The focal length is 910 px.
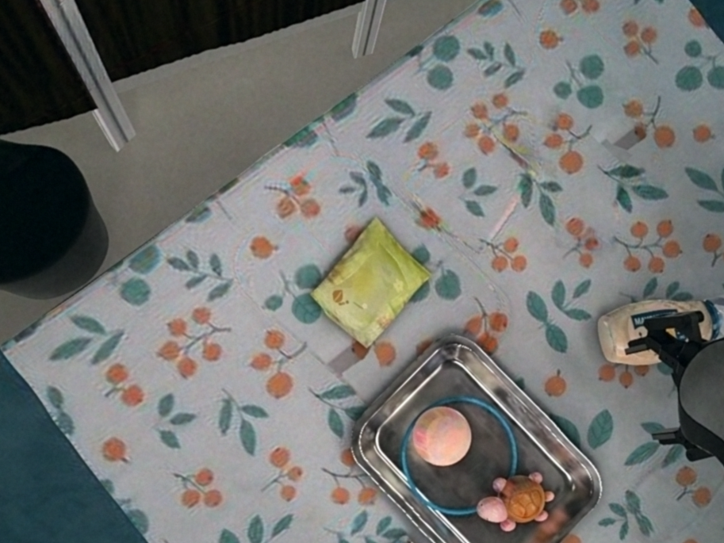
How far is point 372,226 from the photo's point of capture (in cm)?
105.2

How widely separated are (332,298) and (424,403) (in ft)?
0.52

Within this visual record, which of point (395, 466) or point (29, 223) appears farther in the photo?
point (29, 223)

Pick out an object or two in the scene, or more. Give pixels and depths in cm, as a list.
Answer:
- blue ring [404, 468]: 101.4 cm
- pink orange ball [448, 437]: 96.4 cm
- green packet [365, 285]: 102.9 cm
- black rounded container [18, 194]: 139.2 cm
- toy turtle [525, 500]: 99.2 cm

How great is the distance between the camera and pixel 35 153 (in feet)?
4.65

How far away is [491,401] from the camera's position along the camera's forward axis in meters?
1.04

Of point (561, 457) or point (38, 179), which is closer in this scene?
point (561, 457)

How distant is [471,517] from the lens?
1.01 m

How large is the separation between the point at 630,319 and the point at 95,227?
0.94m

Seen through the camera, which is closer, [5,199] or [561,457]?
[561,457]

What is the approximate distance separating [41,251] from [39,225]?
0.134ft

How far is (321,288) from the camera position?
1029 millimetres

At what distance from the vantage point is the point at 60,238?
4.626 feet

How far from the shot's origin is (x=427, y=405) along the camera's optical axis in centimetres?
103.2

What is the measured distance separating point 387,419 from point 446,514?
123mm

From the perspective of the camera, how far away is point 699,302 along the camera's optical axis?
41.13 inches

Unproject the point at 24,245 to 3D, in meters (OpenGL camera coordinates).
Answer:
(-0.513, 0.040, -1.386)

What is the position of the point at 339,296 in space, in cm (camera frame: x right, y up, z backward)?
(-2.5, -2.8, -102.5)
